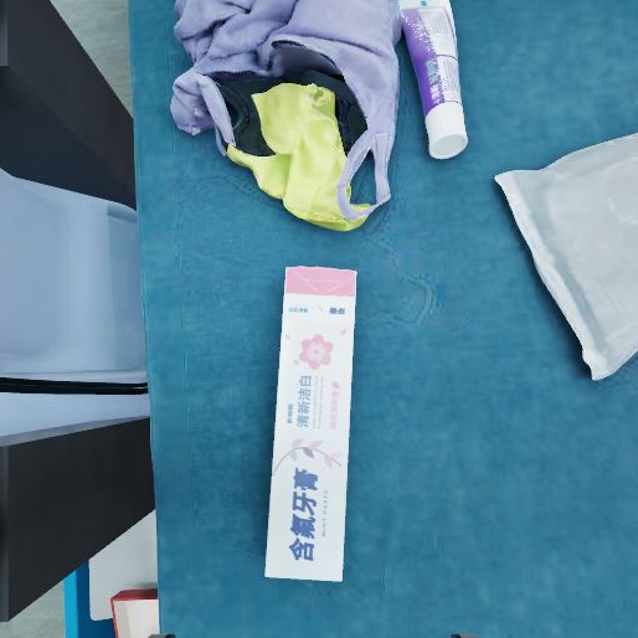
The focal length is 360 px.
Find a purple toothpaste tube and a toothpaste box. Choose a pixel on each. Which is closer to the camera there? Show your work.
Purple toothpaste tube: at (443, 80), depth: about 31.3 cm
Toothpaste box: at (310, 422), depth: about 27.0 cm
Comparison: 27.0 < 31.3
Answer: toothpaste box
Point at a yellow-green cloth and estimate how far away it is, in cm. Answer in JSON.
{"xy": [317, 137], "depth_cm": 31.1}
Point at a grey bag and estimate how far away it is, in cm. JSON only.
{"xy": [622, 281], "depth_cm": 29.3}
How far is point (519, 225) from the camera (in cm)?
32.0
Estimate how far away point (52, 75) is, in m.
0.415
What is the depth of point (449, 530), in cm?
30.1
